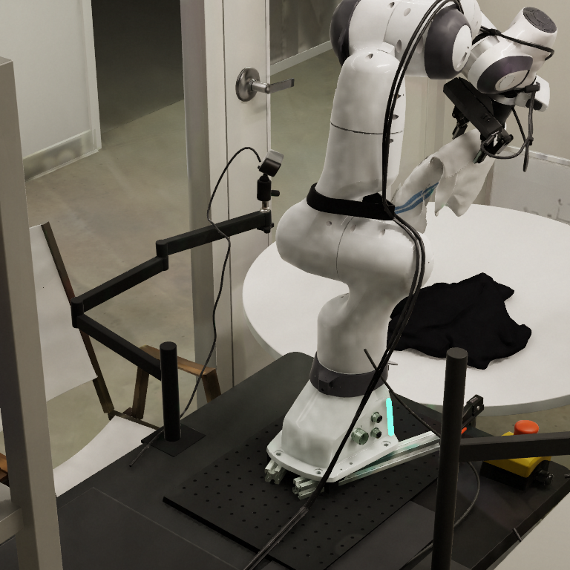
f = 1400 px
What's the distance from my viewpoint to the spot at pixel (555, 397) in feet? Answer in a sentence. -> From where the picture was taken, the spot at pixel (555, 397) is about 9ft away.
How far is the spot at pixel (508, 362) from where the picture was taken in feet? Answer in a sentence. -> Seen from the camera, the spot at pixel (508, 362) lies at a depth of 9ft.
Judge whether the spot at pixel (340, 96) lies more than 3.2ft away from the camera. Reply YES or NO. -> YES
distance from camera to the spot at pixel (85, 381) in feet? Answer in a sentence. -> Measured from the camera, the spot at pixel (85, 381) is 10ft away.
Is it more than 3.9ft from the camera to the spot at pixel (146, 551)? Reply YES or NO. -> YES
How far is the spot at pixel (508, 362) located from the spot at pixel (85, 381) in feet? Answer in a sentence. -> Taking depth into account, the spot at pixel (508, 362) and the spot at pixel (85, 381) are 3ft apart.
